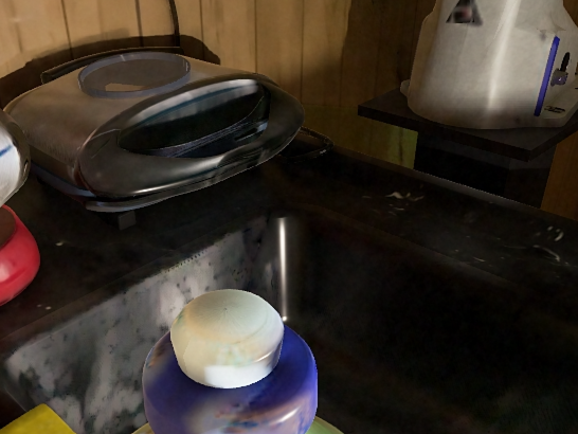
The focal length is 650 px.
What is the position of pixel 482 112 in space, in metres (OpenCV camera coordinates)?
(0.189, -0.102, 0.703)

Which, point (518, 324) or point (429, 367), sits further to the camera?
point (429, 367)

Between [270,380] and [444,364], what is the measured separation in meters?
0.44

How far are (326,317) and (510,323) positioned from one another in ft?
0.52

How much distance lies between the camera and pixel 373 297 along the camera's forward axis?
0.55 metres

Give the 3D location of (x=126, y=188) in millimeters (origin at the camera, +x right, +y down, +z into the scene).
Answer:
(-123, -22, 489)

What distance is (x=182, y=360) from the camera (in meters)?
0.09

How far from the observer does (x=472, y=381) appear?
0.50 m

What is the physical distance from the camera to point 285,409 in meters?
0.09

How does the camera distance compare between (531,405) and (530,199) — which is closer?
(531,405)

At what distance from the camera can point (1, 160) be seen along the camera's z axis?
6.19 inches

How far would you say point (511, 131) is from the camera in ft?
2.30

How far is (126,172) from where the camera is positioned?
497 millimetres

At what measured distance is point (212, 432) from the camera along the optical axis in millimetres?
90

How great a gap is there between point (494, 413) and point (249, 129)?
322 millimetres

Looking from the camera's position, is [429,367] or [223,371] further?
[429,367]

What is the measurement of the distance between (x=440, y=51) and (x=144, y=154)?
0.34 metres
